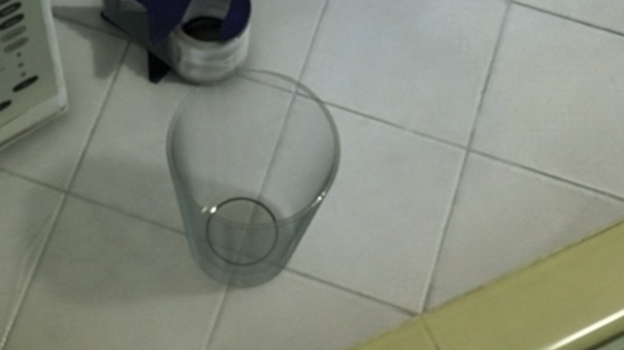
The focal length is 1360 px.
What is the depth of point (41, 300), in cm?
78.3
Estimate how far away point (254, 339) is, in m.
0.77
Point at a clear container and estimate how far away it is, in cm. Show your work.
Pixel: (236, 136)
Edge pixels: (176, 195), (340, 153)
Size in pixels = √((340 - 176)² + (195 - 153)²) = 169 px
Actual size ≈ 8.4 cm
Distance from the camera = focal length · actual size / size in pixels = 1360 · 8.4 / 169 = 67.6 cm
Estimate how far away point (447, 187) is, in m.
0.81
